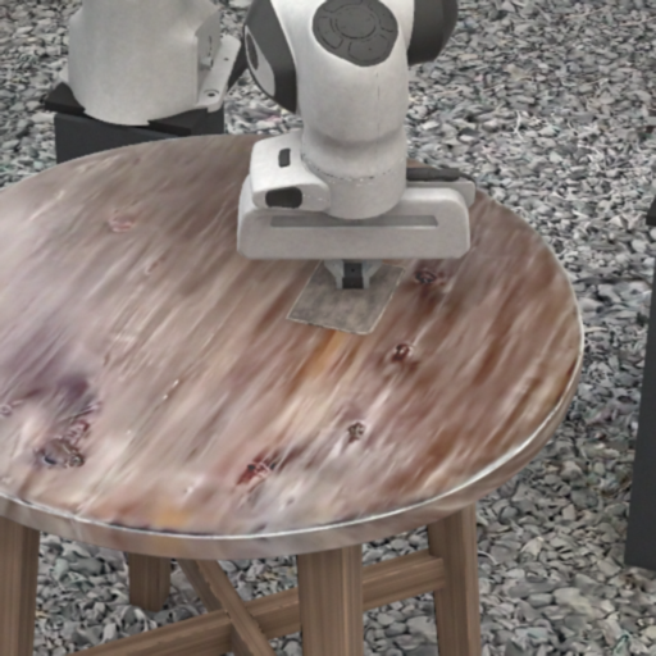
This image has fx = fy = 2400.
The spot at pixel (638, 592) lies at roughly 2.61 m from the camera.
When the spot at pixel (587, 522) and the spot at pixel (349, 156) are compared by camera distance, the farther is the spot at pixel (587, 522).
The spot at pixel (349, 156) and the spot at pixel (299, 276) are 0.21 m apart.
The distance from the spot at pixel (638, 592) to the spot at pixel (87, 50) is 0.83 m.
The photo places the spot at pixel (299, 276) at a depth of 2.14 m.
